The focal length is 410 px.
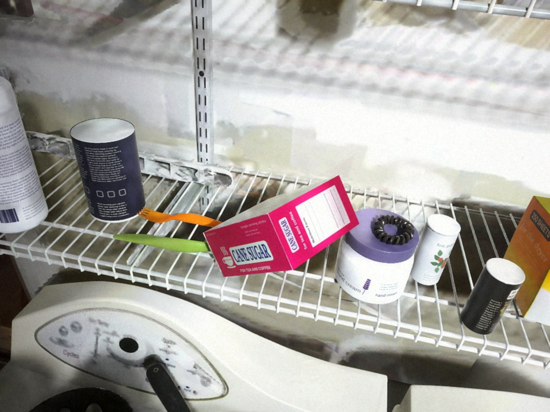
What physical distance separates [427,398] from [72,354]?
60.2cm

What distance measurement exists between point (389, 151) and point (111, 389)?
2.093ft

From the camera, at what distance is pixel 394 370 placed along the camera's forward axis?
1.07 metres

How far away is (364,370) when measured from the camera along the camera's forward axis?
707mm

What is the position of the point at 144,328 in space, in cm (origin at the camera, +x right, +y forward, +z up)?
(-21.7, 68.0, -20.4)

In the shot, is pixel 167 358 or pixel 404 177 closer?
pixel 167 358

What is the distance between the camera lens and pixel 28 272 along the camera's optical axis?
45.83 inches

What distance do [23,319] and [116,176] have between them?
1.181 feet

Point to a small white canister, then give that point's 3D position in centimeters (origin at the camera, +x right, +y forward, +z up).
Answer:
(442, 235), at (20.8, 50.9, -3.6)

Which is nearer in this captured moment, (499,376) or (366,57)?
(366,57)

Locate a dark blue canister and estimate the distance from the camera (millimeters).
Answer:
[117,170], 566 millimeters

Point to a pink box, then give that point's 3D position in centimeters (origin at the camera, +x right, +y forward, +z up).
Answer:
[258, 235], at (-1.8, 44.5, -3.2)

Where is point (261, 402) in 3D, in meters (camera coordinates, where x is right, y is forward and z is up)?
(-0.022, 0.658, -0.316)

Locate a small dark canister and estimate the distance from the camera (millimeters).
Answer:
[506,282], 438 millimeters

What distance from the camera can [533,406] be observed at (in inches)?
23.77

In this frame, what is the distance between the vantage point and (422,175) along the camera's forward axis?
0.74 metres

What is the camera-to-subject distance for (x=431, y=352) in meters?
1.00

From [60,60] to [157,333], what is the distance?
525 millimetres

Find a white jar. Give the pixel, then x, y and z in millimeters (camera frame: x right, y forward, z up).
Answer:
(380, 281), at (127, 494, -91)

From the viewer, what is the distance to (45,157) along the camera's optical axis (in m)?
0.90

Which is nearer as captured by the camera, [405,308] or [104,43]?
[104,43]

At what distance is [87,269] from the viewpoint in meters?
0.57
